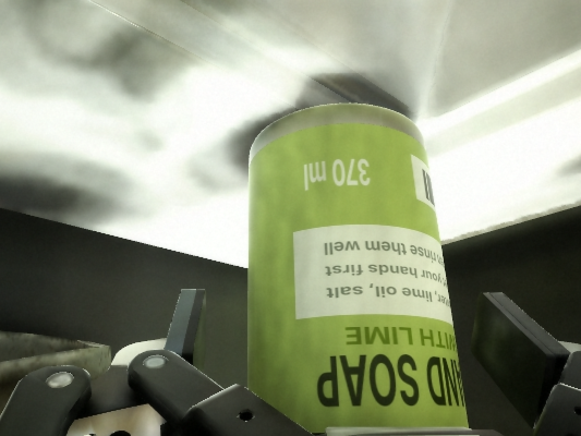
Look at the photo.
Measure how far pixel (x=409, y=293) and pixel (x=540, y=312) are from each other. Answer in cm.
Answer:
It comes to 15.1 centimeters.
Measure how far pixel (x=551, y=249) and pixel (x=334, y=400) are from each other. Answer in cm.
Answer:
It comes to 18.4 centimeters.
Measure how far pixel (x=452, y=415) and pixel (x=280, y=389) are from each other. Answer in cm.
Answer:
It comes to 4.7 centimeters.
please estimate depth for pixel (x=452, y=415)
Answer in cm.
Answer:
14.0 centimeters from the camera.
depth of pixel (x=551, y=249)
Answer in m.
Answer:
0.267 meters from the camera.
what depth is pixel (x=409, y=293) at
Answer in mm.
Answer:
It's 146 millimeters away.
